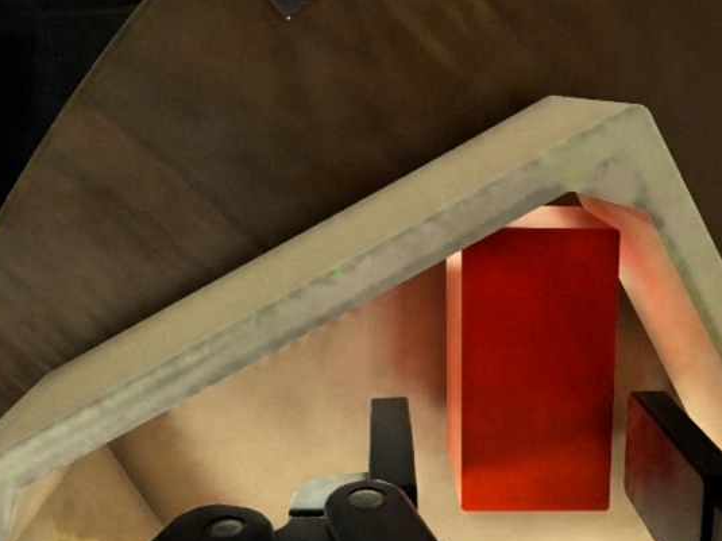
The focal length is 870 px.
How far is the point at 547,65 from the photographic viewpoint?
7.28 inches

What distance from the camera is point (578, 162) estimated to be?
0.424 ft

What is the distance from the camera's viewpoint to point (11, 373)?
0.200 m

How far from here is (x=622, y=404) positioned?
19.5cm

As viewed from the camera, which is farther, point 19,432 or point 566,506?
point 566,506

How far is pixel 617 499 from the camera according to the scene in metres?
0.201

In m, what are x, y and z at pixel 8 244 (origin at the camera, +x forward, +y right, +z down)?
(0.194, -0.077, -0.006)

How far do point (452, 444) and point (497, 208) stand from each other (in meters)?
0.069

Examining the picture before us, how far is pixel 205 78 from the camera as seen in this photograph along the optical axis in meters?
0.186

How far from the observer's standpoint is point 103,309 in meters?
0.197

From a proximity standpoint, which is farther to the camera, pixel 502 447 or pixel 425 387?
pixel 425 387

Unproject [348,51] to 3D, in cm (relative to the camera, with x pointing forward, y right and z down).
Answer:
(18.4, -0.2, -4.7)

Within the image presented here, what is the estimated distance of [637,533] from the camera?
20.3cm

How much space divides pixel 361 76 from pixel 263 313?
72 mm

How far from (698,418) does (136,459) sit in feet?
0.409

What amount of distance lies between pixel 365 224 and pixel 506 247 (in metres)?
0.026

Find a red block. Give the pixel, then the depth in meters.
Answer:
(559, 302), 0.160 meters

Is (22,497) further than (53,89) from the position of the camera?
No
